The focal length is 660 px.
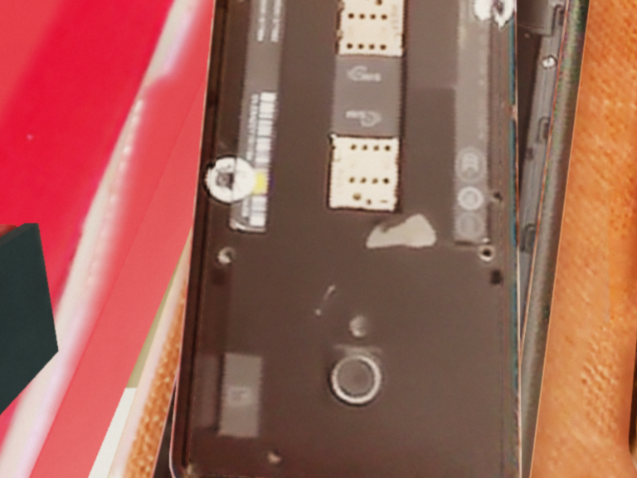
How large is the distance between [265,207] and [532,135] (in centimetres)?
6.7

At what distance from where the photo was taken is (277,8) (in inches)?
6.20

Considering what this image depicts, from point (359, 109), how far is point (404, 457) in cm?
7.7

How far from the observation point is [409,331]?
14.0 cm

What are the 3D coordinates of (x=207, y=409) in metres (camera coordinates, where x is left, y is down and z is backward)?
(0.023, 0.036, -0.138)

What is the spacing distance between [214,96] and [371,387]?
75 mm

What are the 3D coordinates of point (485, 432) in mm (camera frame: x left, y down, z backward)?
(-34, 40, -134)

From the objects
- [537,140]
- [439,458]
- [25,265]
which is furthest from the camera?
[537,140]

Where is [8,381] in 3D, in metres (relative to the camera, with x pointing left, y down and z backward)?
(0.040, 0.018, -0.086)

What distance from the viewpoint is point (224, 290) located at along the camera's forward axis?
0.471 feet

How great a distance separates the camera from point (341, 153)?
0.488 ft

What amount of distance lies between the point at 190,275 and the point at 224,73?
0.048 m

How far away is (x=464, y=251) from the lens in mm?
143

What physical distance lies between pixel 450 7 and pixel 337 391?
0.303 feet

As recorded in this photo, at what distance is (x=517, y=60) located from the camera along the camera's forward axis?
16.2 cm

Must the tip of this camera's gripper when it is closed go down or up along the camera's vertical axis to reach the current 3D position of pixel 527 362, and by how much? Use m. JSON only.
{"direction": "down", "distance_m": 0.022}

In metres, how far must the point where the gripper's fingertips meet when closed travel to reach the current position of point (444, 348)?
0.052

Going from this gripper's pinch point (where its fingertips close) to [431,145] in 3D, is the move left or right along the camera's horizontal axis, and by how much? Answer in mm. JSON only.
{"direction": "right", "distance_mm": 22}

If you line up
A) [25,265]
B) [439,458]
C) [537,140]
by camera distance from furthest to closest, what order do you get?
1. [537,140]
2. [439,458]
3. [25,265]

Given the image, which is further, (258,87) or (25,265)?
(258,87)

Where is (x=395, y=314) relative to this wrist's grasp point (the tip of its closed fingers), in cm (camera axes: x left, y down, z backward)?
(-1.3, 0.9, -4.6)

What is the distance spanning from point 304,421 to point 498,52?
0.309ft

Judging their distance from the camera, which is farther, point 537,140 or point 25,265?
point 537,140

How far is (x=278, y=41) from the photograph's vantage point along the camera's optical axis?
0.156 m

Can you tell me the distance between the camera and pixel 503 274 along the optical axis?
142 millimetres

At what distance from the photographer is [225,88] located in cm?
15.4

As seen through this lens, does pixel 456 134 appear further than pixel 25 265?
Yes
